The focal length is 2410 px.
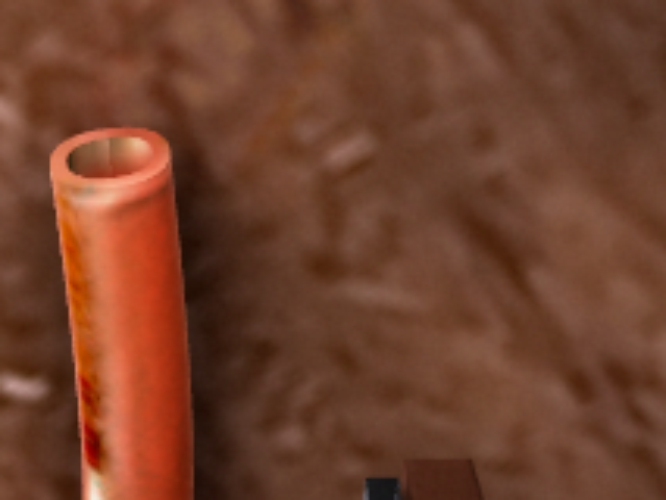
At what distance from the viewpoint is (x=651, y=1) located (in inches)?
6.21

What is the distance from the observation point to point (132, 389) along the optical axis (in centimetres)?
16.3

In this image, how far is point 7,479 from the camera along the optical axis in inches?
6.98

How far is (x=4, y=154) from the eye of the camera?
161 mm

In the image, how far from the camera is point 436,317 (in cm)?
17.1

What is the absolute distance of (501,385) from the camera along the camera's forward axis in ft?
0.574
